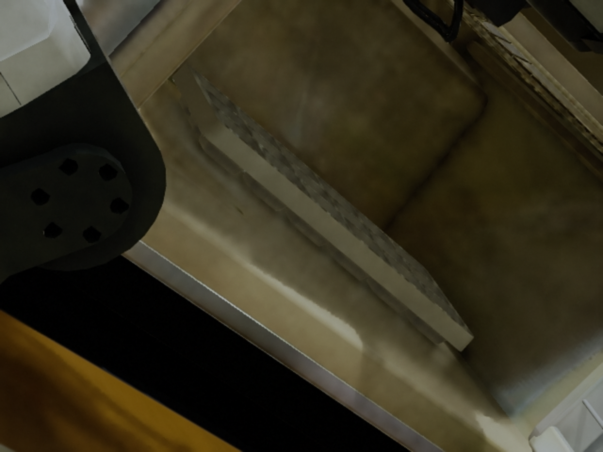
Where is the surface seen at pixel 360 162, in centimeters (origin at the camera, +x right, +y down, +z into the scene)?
(4.4, -4.8, 122.0)

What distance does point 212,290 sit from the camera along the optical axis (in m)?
0.85

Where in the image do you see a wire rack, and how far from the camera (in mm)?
[518,68], 1038 mm

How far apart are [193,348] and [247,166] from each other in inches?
5.57

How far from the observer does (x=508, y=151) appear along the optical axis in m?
1.21

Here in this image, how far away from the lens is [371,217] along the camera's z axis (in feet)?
4.09

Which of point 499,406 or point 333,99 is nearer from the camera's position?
point 499,406

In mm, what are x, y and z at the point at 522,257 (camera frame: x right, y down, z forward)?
(157, 22, 1149)

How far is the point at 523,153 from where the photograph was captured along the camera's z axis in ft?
3.94

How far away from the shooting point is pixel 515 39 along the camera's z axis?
99.8cm

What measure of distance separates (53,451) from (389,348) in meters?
0.31

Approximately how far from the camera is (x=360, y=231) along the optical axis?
1.08 metres

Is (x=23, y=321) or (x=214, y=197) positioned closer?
(x=23, y=321)

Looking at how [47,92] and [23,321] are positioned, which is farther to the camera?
[23,321]

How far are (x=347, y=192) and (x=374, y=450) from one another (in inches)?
10.73

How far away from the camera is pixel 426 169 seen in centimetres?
125.2

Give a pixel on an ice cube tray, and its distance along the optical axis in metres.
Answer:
[230, 129], 0.991 metres

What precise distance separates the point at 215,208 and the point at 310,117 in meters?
0.30

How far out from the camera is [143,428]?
2.663 ft
